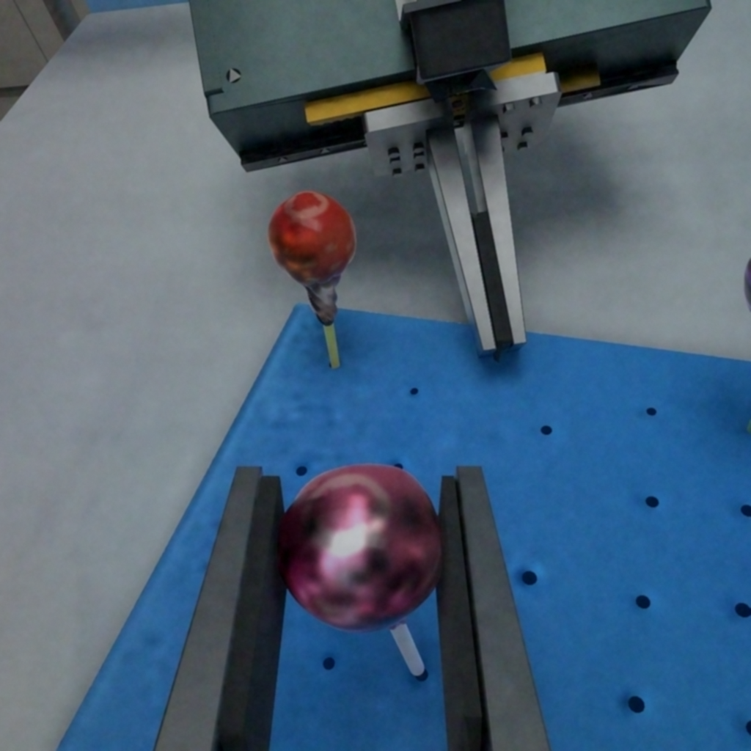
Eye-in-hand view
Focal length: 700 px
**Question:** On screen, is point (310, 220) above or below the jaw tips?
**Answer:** above

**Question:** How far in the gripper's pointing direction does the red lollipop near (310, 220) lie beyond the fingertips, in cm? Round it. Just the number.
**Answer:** 9

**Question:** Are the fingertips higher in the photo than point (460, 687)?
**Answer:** yes

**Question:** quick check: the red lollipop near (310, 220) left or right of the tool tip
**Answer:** left

